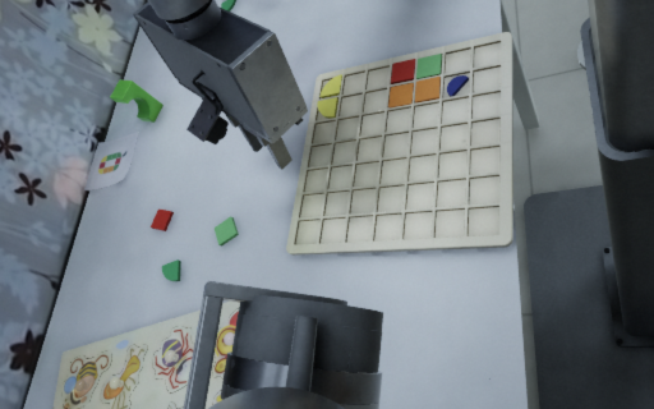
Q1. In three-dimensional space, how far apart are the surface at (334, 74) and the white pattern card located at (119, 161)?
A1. About 0.351 meters

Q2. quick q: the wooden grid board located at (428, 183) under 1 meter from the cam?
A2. Yes

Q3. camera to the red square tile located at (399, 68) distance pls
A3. About 0.565 meters

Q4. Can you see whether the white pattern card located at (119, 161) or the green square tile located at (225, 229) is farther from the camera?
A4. The white pattern card

